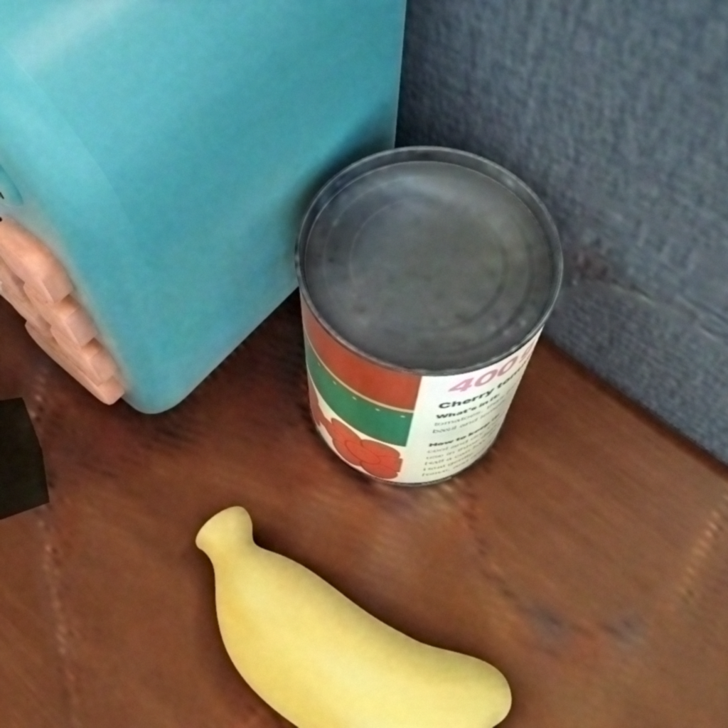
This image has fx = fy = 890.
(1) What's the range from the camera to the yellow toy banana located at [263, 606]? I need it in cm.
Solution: About 23 centimeters
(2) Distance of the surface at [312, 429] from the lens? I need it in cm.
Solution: About 28 centimeters
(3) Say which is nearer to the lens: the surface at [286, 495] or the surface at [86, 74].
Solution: The surface at [86, 74]
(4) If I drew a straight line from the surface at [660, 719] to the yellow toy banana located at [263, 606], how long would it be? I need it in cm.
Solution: About 11 centimeters
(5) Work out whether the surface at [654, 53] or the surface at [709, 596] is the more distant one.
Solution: The surface at [709, 596]
